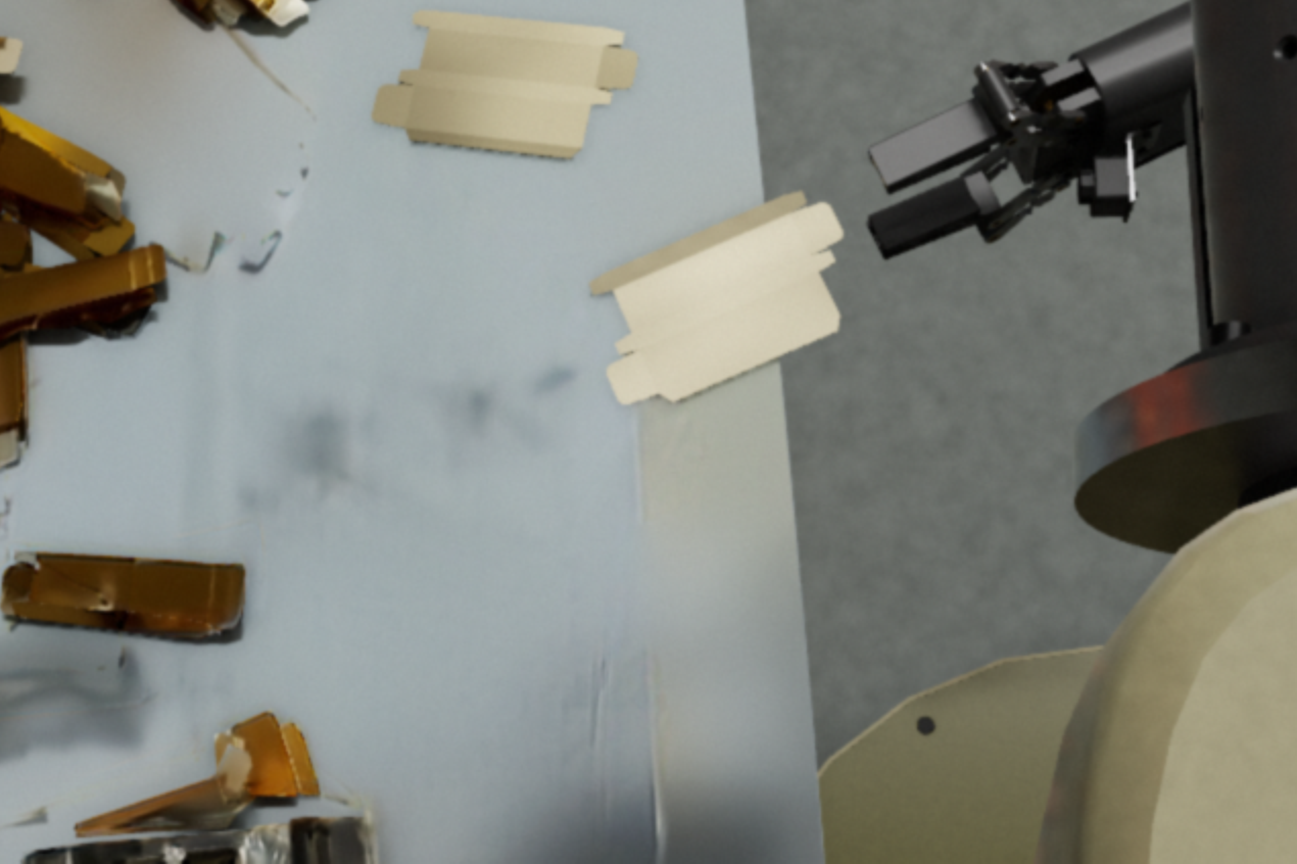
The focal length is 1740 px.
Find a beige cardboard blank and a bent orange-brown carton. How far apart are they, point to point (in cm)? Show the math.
Beige cardboard blank: at (705, 297), depth: about 91.5 cm
Bent orange-brown carton: at (274, 748), depth: about 86.6 cm
Offset across the image: about 31.5 cm
Depth offset = 91.5 - 86.6 = 4.9 cm
Straight-line distance = sqrt(offset across the image^2 + depth offset^2) = sqrt(31.5^2 + 4.9^2) = 31.9 cm
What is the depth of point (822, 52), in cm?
177.7
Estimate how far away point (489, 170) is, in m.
0.96
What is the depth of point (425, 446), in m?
0.91
